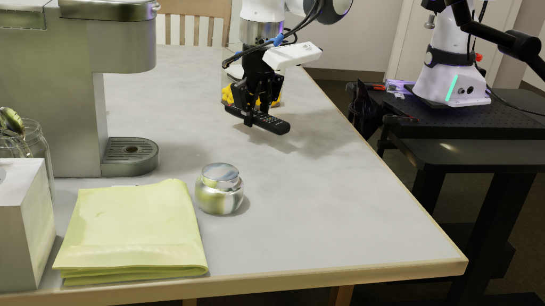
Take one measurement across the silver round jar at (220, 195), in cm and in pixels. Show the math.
Real size ≈ 8.1 cm
Endpoints: (194, 194), (243, 196)
Apparent size = √((243 − 194)² + (196 − 194)²) = 49 px
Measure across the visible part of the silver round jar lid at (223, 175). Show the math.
Real size ≈ 6.1 cm
Endpoints: (201, 175), (238, 175)
Apparent size = 238 − 201 = 37 px
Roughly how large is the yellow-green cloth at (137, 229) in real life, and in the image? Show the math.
Real size ≈ 17.8 cm
Endpoints: (65, 236), (197, 225)
Apparent size = √((197 − 65)² + (236 − 225)²) = 132 px
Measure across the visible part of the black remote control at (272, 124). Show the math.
Real size ≈ 8.5 cm
Endpoints: (253, 116), (288, 131)
Apparent size = √((288 − 253)² + (131 − 116)²) = 38 px
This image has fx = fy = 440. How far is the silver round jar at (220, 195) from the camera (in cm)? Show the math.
Distance = focal length × real size / apparent size = 440 × 8.1 / 49 = 72.7 cm
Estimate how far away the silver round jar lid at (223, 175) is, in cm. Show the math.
Distance = focal length × real size / apparent size = 440 × 6.1 / 37 = 72.5 cm
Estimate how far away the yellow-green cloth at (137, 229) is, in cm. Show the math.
Distance = focal length × real size / apparent size = 440 × 17.8 / 132 = 59.3 cm
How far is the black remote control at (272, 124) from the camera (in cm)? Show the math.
Distance = focal length × real size / apparent size = 440 × 8.5 / 38 = 98.4 cm
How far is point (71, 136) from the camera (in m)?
0.733
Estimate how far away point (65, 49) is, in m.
0.667
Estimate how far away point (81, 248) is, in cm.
57.2
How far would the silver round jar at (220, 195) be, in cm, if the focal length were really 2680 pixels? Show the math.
Distance = focal length × real size / apparent size = 2680 × 8.1 / 49 = 443.0 cm
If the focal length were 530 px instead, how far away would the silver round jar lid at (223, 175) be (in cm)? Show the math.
Distance = focal length × real size / apparent size = 530 × 6.1 / 37 = 87.4 cm
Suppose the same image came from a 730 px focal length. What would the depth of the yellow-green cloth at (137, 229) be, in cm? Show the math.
Distance = focal length × real size / apparent size = 730 × 17.8 / 132 = 98.4 cm
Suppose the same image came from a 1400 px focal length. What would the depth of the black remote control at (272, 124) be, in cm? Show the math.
Distance = focal length × real size / apparent size = 1400 × 8.5 / 38 = 313.2 cm
